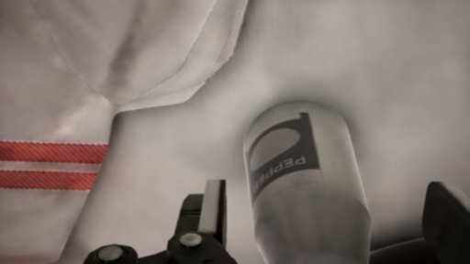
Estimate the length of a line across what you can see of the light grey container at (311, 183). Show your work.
True size ~ 3.9 cm
Edge pixels: (248, 192), (360, 177)
Apparent size = sqrt((360 - 248)**2 + (192 - 177)**2) = 113 px
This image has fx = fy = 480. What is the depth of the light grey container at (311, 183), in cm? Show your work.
Depth = focal length * true size / apparent size = 480 * 3.9 / 113 = 16.6 cm
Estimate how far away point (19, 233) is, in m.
0.22
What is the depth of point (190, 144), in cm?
20.1
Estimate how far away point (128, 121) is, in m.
0.19
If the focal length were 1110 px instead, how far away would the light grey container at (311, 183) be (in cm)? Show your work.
Depth = focal length * true size / apparent size = 1110 * 3.9 / 113 = 38.3 cm
